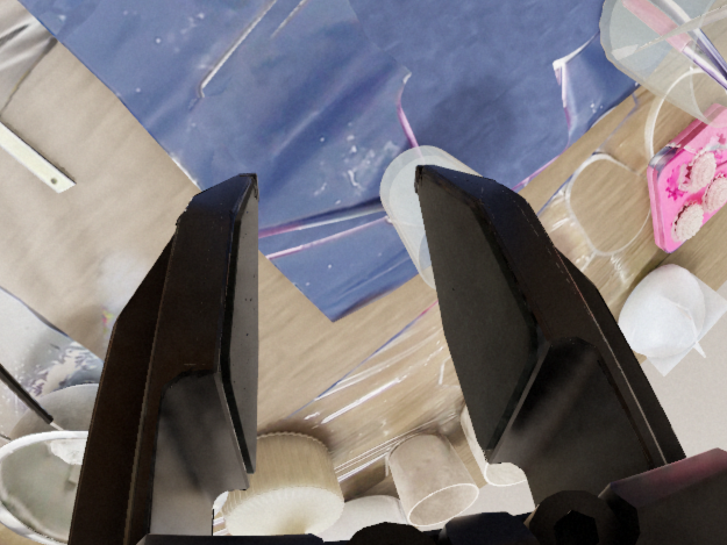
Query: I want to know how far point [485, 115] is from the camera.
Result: 0.262 metres
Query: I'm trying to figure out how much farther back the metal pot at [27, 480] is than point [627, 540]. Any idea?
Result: 0.249 metres
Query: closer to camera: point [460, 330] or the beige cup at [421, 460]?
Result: point [460, 330]
